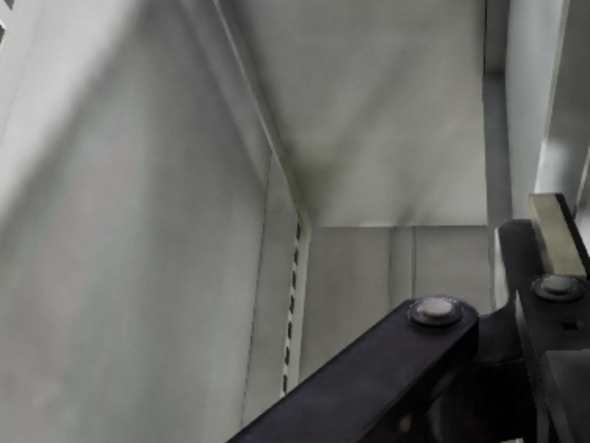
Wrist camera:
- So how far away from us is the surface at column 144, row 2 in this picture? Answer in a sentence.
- It's 53.3 centimetres away.
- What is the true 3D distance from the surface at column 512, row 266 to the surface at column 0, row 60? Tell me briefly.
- Approximately 23.0 centimetres.
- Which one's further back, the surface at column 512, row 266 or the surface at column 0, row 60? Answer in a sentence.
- The surface at column 0, row 60 sits farther back.
